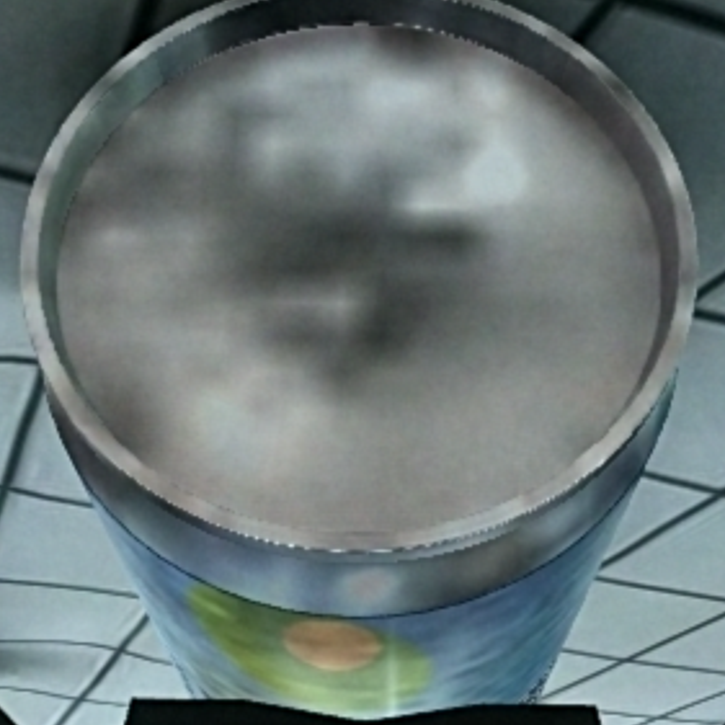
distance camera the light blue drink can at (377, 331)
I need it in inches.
It's about 4.0 in away.

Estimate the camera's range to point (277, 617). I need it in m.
0.102 m, roughly.

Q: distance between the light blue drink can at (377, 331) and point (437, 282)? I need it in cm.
Approximately 0.6 cm.

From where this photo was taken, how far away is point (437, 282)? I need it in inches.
4.1 in or so.

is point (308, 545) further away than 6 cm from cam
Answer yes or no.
yes

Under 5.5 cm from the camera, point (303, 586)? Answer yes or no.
no

